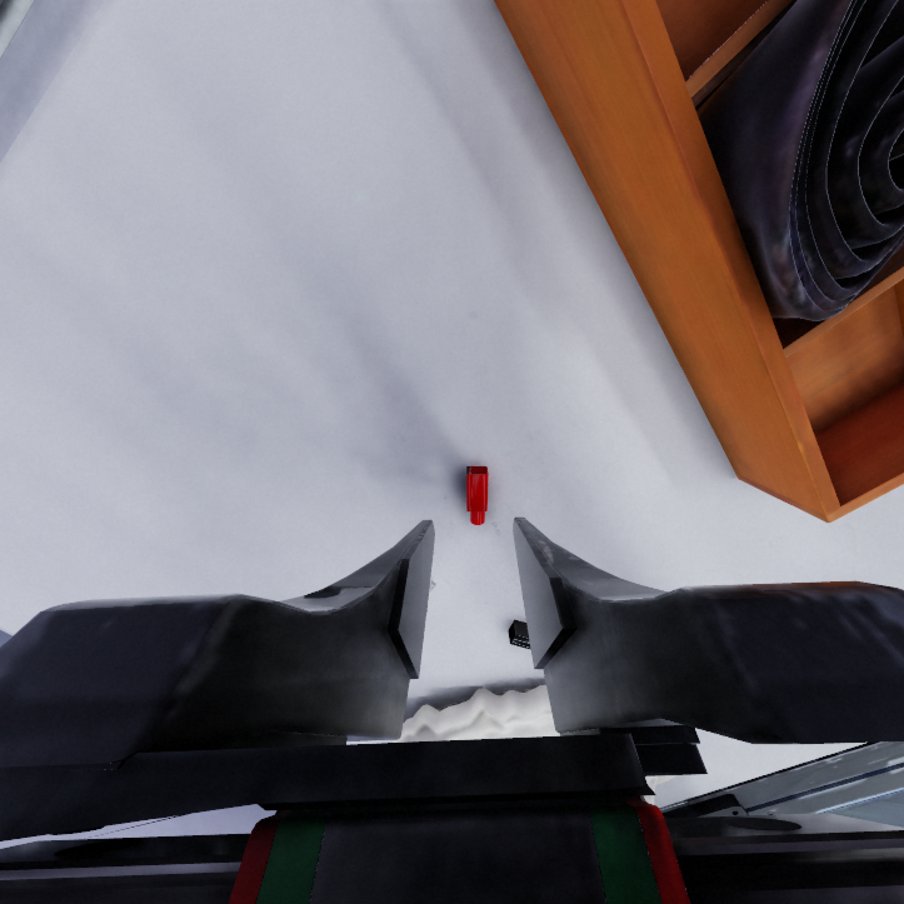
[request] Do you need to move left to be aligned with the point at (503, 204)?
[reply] No
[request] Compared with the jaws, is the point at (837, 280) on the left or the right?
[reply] Right
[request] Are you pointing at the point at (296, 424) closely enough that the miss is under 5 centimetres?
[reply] No
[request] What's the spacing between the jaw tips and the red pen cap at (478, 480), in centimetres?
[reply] About 2.7 centimetres
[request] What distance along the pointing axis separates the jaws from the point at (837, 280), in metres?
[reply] About 0.029 metres
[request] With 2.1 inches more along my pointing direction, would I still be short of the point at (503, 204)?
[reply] Yes
